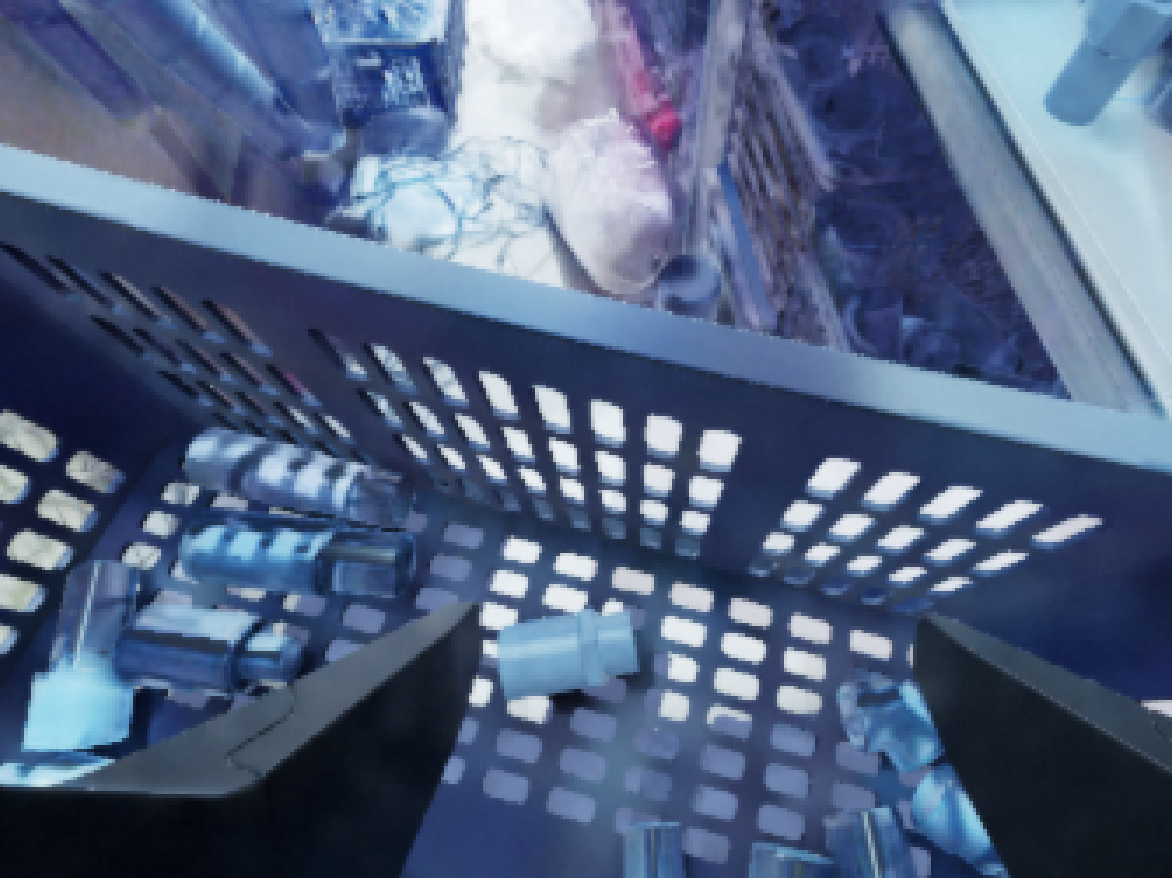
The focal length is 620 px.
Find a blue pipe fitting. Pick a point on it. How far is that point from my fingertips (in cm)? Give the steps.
Where the fingertips would meet: at (699, 642), depth ≈ 10.7 cm
Blue pipe fitting: at (575, 641), depth ≈ 25.6 cm
Ahead = object depth - fingertip depth = 25.6 - 10.7 = 14.9 cm
Right of the fingertips ≈ -4.1 cm
Down from the fingertips ≈ 4.7 cm
Distance = sqrt(ahead^2 + right^2 + down^2) = sqrt(14.9^2 + (-4.1)^2 + 4.7^2) = 16.2 cm
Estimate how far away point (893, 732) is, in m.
0.253
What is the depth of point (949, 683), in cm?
9.4
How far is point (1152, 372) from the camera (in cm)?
25.8
